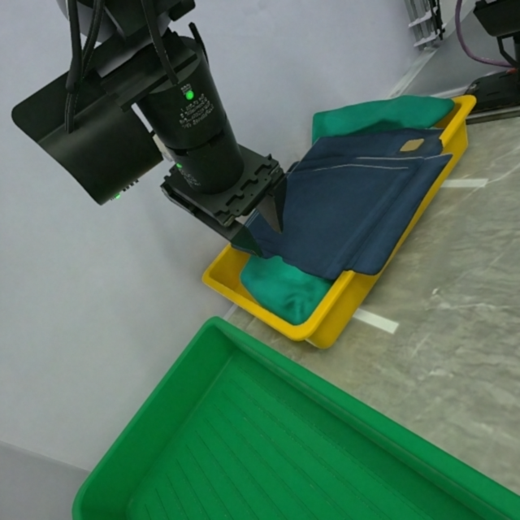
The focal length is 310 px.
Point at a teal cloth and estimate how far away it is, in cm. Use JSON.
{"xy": [405, 114], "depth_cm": 42.0}
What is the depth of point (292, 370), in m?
0.273
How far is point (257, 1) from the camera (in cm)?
47.7
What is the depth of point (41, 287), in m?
0.390
